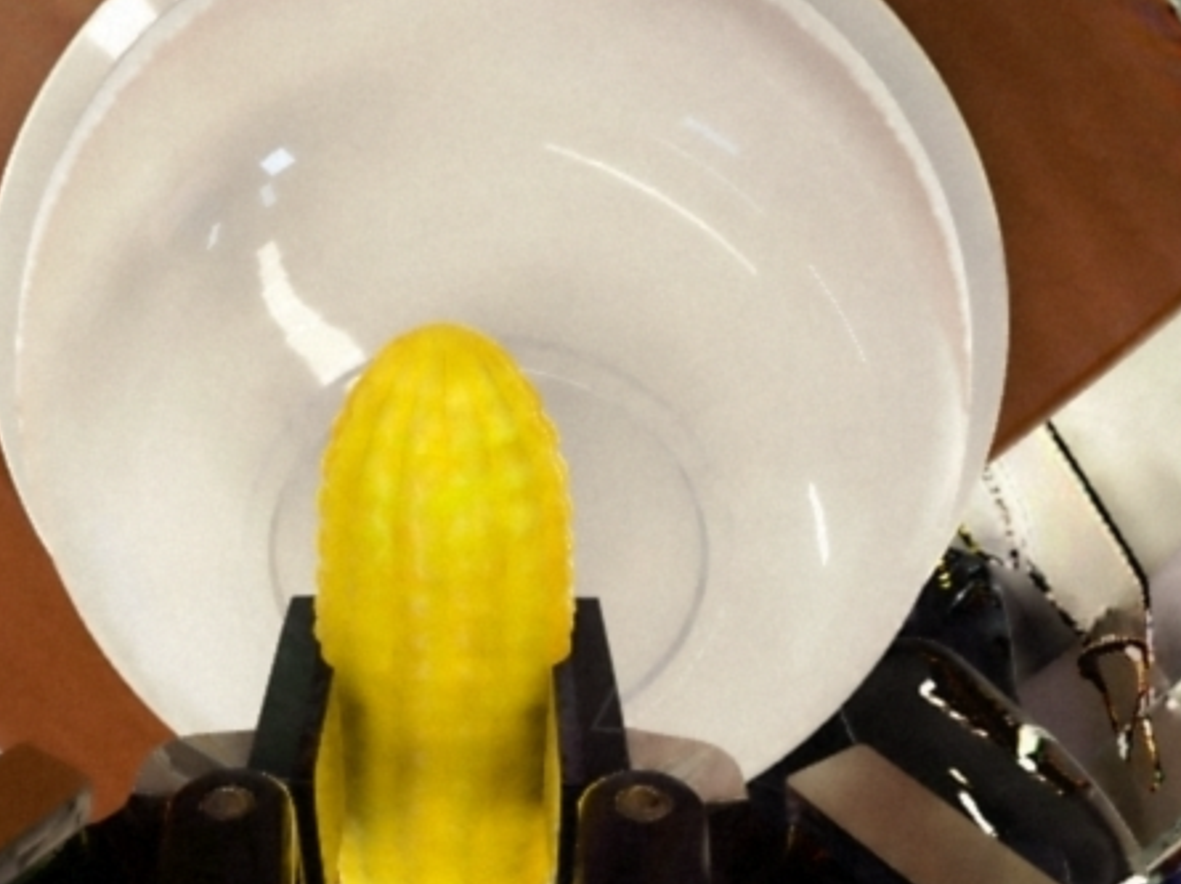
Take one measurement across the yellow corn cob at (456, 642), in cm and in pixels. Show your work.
True size ≈ 2.8 cm
Opposite edges: (318, 640), (570, 645)
Apparent size = √((570 − 318)² + (645 − 640)²) = 252 px
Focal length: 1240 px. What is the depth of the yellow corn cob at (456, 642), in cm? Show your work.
Distance = focal length × true size / apparent size = 1240 × 2.8 / 252 = 13.8 cm
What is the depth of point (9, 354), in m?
0.240
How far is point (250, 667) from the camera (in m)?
0.184
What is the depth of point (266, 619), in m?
0.179
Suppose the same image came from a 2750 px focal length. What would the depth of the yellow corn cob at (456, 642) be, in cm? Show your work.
Distance = focal length × true size / apparent size = 2750 × 2.8 / 252 = 30.6 cm
